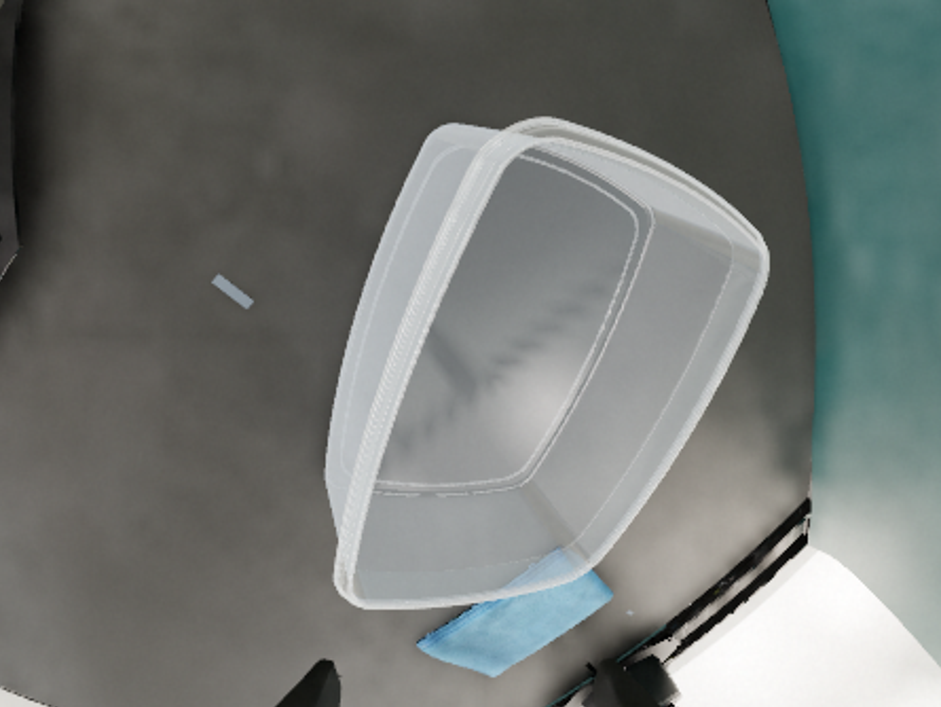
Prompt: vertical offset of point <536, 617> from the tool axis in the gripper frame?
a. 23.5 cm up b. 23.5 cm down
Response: b.

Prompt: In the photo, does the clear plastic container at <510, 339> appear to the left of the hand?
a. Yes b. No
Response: b.

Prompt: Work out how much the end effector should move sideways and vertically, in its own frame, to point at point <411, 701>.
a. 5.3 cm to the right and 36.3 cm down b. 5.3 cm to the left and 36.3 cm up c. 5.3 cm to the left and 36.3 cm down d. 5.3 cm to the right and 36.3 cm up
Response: c.

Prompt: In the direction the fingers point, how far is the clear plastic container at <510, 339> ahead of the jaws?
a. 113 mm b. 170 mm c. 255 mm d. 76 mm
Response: b.

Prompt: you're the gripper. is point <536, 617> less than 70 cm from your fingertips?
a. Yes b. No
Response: a.

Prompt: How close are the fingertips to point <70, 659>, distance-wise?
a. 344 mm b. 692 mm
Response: a.

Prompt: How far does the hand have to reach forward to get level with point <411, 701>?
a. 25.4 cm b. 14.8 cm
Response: a.

